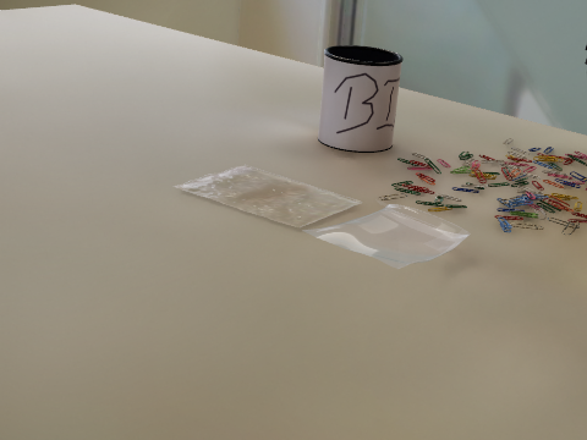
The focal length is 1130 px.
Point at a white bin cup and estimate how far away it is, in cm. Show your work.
Pixel: (346, 108)
Edges: (321, 95), (397, 103)
Apparent size = sqrt((397 - 321)^2 + (103 - 95)^2) = 76 px
Physical size ≈ 8.1 cm
Distance = focal length * physical size / apparent size = 1130 * 8.1 / 76 = 120.4 cm
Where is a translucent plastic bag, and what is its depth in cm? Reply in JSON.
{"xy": [402, 243], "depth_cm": 88.9}
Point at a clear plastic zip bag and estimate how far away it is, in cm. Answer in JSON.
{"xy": [243, 180], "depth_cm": 106.4}
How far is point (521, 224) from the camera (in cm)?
102.6
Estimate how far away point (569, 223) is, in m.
1.040
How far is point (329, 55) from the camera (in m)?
1.184
